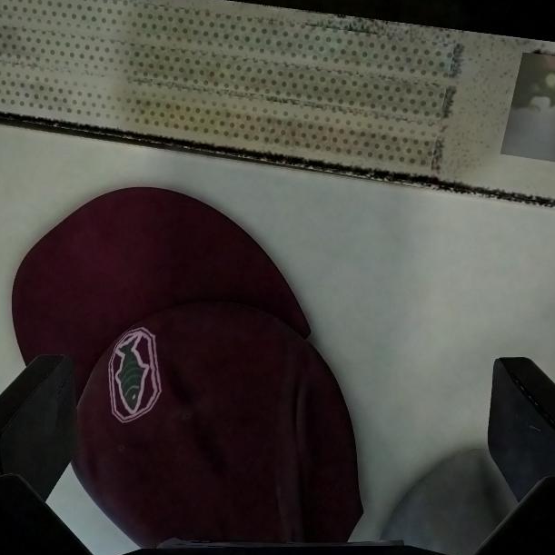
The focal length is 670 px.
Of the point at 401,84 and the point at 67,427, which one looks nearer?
the point at 67,427

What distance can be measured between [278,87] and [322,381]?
0.854ft

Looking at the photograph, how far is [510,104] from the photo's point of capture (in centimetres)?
52.0

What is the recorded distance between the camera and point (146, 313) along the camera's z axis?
15.64 inches

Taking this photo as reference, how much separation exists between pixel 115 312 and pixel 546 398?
0.319 metres

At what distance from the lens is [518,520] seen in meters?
0.069

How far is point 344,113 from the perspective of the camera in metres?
0.539

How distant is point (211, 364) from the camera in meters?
0.357

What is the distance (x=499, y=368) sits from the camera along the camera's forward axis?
13.4cm

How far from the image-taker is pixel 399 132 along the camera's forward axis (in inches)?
21.14

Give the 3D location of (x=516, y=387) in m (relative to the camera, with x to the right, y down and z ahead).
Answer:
(0.043, 0.020, 0.121)

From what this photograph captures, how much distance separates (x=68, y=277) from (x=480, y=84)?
0.341m

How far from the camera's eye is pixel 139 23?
0.544 metres

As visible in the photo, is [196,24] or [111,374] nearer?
[111,374]

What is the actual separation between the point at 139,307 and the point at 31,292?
2.91 inches

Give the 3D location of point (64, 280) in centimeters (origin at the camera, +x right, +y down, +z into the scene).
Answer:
(-13.0, 0.2, 40.7)

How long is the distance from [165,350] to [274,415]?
8.2 centimetres

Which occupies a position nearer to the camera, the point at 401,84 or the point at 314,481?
the point at 314,481

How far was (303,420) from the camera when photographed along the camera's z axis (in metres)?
0.386

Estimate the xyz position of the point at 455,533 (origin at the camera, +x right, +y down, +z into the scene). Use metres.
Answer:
(0.100, 0.144, 0.377)

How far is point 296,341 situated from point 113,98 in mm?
299

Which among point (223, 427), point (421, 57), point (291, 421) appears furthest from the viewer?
point (421, 57)

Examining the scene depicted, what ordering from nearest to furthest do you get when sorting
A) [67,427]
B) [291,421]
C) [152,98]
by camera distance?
1. [67,427]
2. [291,421]
3. [152,98]
